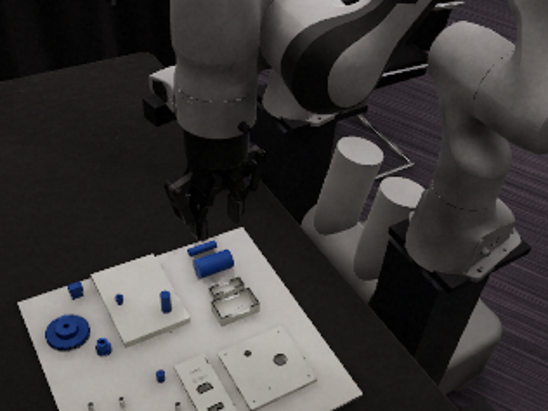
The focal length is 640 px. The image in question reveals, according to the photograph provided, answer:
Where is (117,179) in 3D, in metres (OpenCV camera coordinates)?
(-0.292, -0.047, 1.231)

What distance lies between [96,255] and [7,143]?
0.36 m

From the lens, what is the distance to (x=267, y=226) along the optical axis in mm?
1163

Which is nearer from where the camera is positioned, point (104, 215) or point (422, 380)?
point (422, 380)

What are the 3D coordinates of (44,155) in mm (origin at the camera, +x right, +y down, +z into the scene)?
(-437, -93, 1270)

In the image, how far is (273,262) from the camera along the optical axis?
109.8cm

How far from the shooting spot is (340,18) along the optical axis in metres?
0.60

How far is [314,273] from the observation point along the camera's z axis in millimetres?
1086

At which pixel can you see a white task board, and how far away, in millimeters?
(243, 403), 888 millimeters

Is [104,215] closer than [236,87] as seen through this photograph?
No

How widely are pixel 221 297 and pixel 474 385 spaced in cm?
108.3

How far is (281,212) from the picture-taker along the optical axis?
3.912 feet

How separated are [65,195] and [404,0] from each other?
788mm

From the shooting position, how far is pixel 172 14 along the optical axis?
636 mm

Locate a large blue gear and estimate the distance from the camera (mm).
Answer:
(58, 335), 938 mm

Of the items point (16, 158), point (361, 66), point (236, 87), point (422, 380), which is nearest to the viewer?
point (361, 66)

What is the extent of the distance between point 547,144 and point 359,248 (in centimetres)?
58.2

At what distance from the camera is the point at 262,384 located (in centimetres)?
90.2

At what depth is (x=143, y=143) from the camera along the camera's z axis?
1.32 m
